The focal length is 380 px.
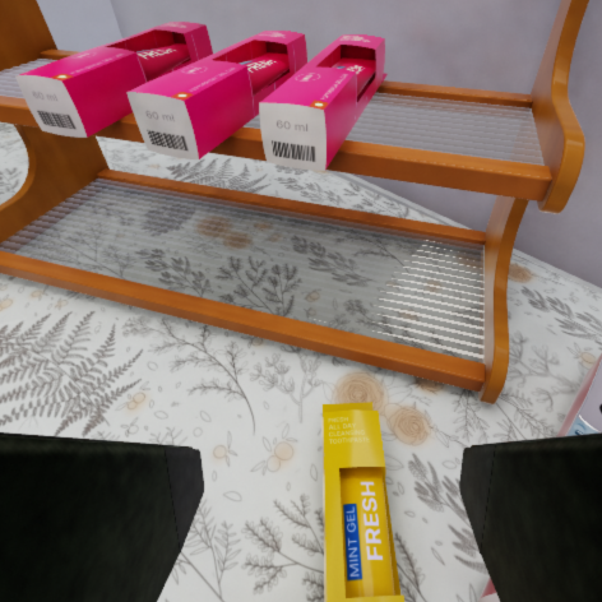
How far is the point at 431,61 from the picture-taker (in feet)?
1.179

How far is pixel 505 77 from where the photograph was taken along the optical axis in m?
0.317

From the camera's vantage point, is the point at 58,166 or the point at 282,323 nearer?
the point at 282,323

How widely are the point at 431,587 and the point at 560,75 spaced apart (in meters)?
0.312

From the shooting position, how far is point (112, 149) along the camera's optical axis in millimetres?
591

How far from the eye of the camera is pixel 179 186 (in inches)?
18.28

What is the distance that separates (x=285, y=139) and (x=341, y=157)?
4.2 cm

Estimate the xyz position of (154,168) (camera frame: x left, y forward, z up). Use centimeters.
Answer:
(20.2, 54.4, 18.9)

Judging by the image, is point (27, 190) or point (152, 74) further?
point (27, 190)

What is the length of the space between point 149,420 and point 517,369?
27.7 centimetres

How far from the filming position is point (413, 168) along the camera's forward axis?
0.694 feet

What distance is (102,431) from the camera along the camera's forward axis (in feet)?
0.952

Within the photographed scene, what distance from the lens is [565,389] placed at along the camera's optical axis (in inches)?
11.02

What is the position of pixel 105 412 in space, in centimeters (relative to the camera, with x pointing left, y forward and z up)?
(13.8, 30.0, -7.7)

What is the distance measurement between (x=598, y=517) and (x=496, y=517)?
2.9 centimetres

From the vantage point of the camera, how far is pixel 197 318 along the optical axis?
1.096ft

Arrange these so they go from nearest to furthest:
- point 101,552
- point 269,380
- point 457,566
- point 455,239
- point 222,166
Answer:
point 101,552, point 457,566, point 269,380, point 455,239, point 222,166

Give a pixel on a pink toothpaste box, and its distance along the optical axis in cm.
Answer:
(299, 138), 19.4 cm
